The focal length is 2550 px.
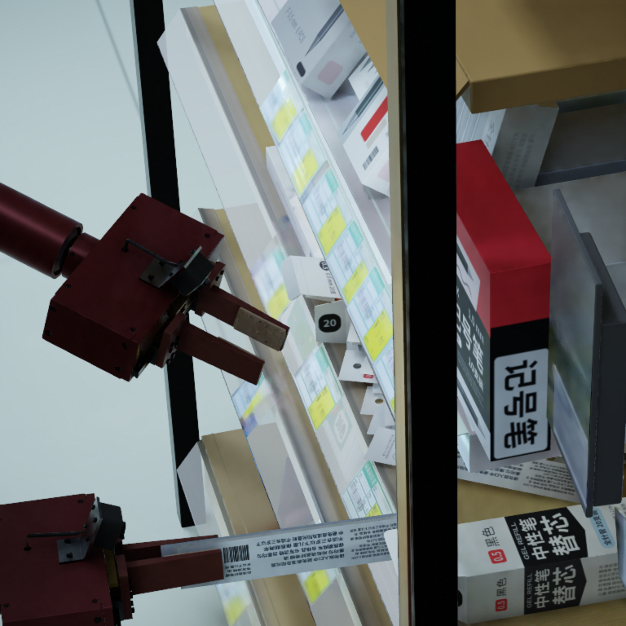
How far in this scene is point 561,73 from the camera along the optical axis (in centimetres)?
144.3

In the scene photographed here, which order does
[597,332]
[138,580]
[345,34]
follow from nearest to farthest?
[597,332] → [138,580] → [345,34]

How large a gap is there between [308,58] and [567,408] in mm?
575

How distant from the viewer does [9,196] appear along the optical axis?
1.90 meters

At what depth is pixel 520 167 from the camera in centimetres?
161.4

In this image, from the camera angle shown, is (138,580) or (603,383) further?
(138,580)

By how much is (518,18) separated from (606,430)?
10.61 inches

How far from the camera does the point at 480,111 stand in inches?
56.85

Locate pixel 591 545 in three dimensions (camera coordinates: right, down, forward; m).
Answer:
(0.190, 0.159, 1.737)

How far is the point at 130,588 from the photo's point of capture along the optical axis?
1742mm

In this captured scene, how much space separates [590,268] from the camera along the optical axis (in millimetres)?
1312

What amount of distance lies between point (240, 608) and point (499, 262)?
1150 millimetres

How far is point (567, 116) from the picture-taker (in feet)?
5.52

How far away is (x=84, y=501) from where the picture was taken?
180.5cm

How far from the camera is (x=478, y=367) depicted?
1.54 meters

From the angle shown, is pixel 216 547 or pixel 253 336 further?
pixel 253 336

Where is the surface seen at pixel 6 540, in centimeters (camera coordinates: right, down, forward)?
(-21.3, 15.8, 176.9)

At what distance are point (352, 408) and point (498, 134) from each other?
403mm

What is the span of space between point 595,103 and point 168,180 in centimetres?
93.0

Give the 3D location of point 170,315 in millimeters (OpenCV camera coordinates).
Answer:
(-104, 2, 1863)

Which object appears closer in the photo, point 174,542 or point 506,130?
point 506,130

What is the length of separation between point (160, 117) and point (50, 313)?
2.332ft

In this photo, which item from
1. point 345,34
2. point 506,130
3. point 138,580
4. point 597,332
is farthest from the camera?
point 345,34
